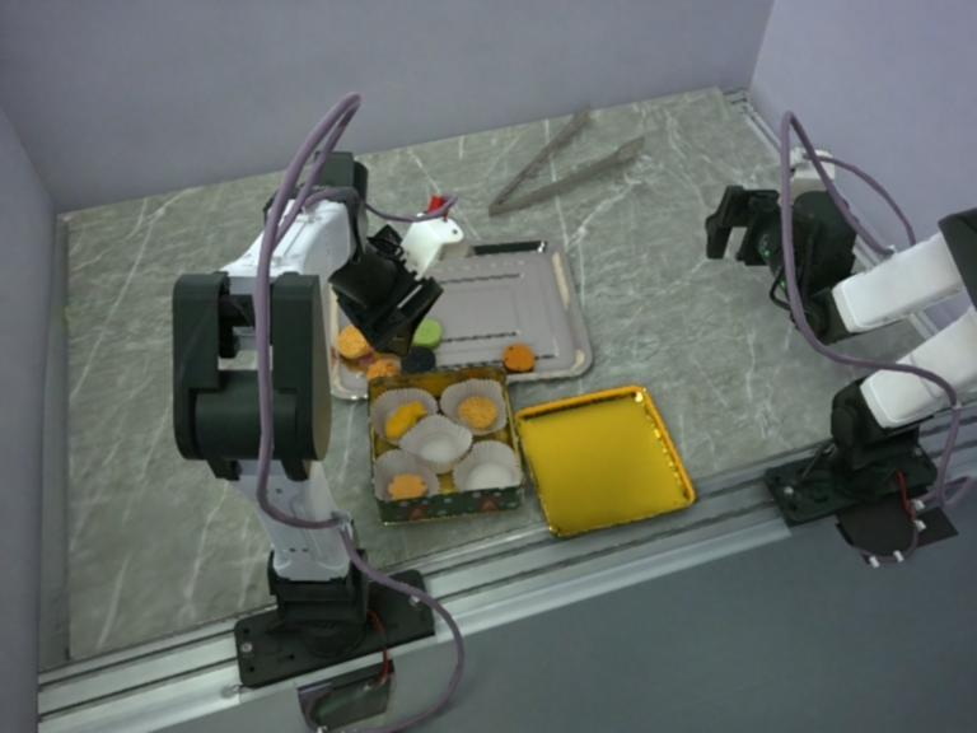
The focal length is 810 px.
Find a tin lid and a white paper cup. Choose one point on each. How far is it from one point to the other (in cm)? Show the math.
Tin lid: pixel (595, 458), depth ≈ 97.6 cm
White paper cup: pixel (482, 387), depth ≈ 101.4 cm
Gap across the image ≈ 16.1 cm
Depth gap = 101.4 - 97.6 = 3.8 cm
Distance = √(gap across the image² + depth gap²) = √(16.1² + 3.8²) = 16.5 cm
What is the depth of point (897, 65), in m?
1.132
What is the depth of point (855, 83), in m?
1.222
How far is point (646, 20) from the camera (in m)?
1.291
